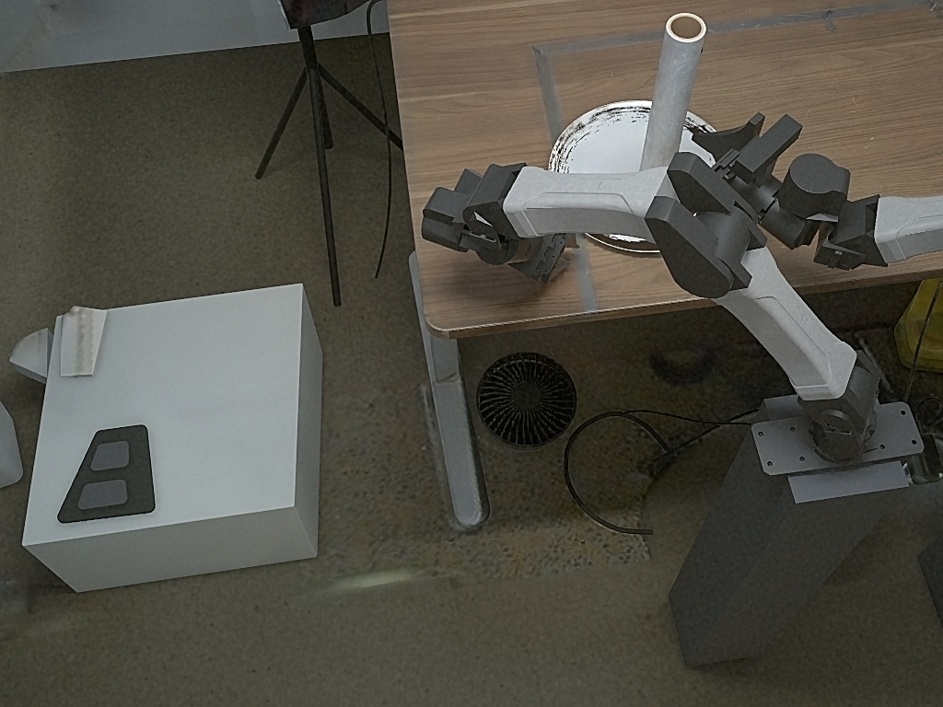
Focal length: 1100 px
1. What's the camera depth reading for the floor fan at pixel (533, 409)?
2.25m
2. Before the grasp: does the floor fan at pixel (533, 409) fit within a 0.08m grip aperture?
No
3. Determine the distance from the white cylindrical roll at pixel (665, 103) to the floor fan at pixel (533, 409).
0.99m
